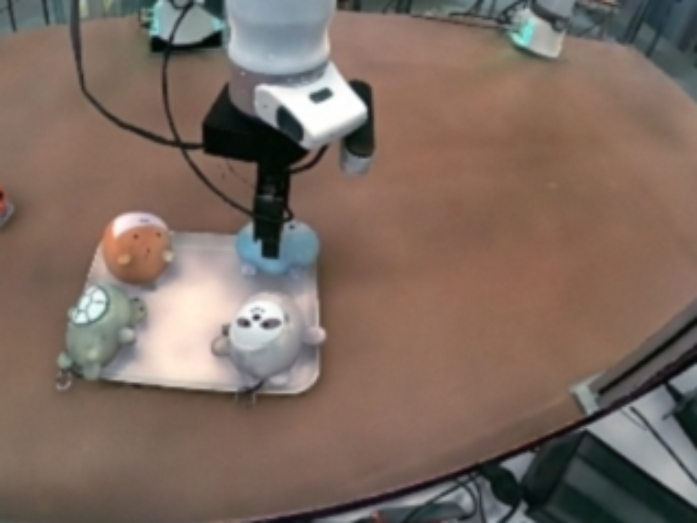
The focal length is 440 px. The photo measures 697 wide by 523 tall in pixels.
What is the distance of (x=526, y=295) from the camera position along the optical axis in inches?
24.39

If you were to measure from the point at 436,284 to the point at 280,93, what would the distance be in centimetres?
37.5

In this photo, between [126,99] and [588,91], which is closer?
[126,99]

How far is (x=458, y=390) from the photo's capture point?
1.716ft

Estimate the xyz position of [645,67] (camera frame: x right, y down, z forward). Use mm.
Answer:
(1143, -714, 1312)

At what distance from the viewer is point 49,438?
1.341 ft

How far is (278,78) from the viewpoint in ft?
1.058

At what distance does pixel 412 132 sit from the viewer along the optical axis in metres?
0.813

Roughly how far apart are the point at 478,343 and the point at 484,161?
384mm

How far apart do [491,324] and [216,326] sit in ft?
1.183

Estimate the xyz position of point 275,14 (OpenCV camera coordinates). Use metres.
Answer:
(-0.054, -0.173, 0.277)

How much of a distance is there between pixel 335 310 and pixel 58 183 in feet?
1.652

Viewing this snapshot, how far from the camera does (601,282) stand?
651 millimetres

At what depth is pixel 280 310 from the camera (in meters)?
0.465

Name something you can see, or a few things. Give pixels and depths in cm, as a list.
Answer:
- round plush toy (139,240): 49.6 cm
- turtle plush toy (89,335): 42.3 cm
- grey plush toy (267,337): 45.1 cm

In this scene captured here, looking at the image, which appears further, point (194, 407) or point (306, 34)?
point (194, 407)

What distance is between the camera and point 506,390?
528 mm
